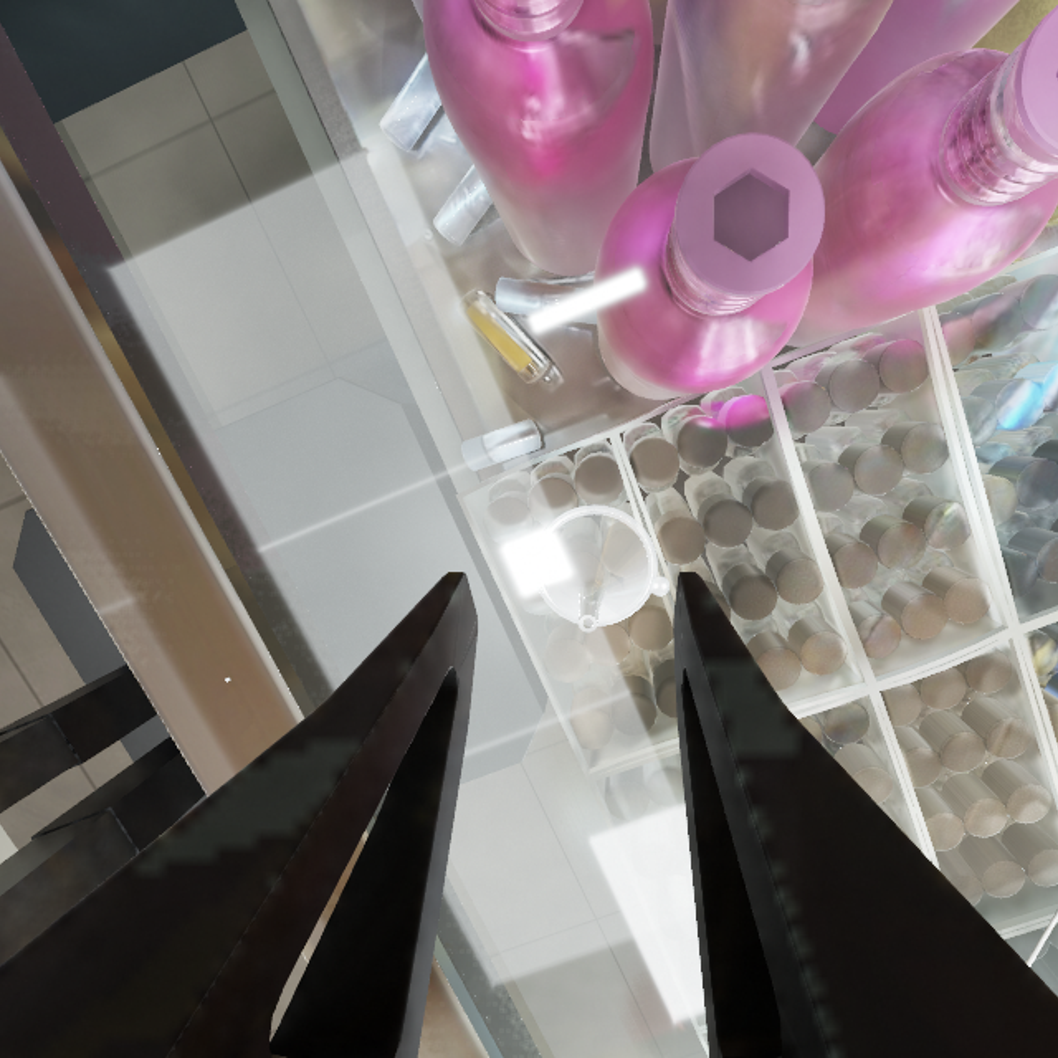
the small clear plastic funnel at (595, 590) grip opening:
29 millimetres
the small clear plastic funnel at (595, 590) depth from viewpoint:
114 millimetres
